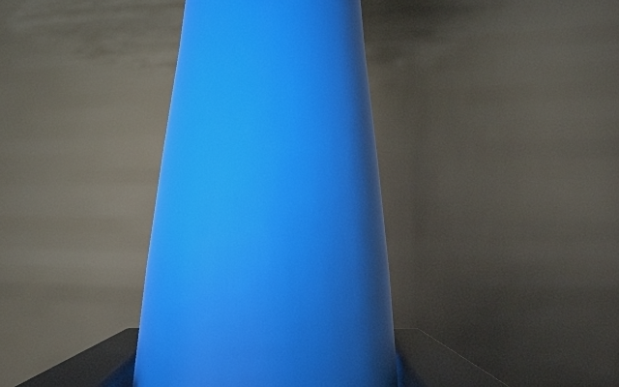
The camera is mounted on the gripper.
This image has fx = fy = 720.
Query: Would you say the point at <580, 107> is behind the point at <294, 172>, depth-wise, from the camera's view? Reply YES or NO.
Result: YES
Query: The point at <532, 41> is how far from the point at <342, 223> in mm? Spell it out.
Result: ninety millimetres
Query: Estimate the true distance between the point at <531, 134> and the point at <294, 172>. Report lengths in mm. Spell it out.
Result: seventy-seven millimetres
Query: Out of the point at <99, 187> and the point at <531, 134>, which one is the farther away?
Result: the point at <99, 187>
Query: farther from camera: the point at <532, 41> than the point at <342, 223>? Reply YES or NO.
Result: YES
